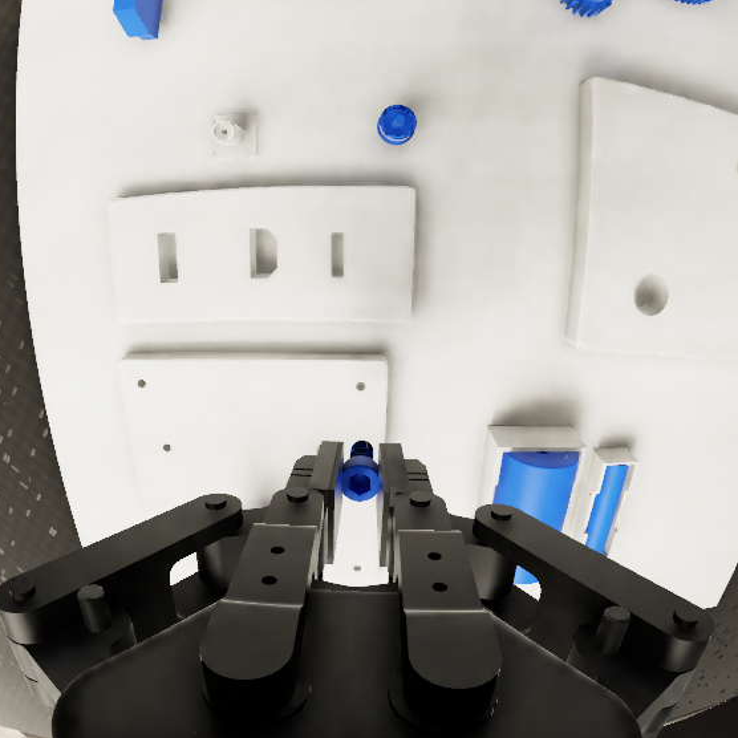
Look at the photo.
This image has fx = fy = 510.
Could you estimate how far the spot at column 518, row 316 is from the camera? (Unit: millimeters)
198 mm
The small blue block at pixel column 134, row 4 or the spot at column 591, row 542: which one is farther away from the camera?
the spot at column 591, row 542
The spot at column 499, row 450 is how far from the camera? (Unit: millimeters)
194 mm
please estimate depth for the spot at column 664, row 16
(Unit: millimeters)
156 mm
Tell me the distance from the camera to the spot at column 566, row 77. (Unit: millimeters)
168 mm
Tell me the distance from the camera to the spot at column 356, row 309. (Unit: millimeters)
188 mm
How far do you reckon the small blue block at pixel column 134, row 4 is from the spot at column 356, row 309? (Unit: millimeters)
140 mm
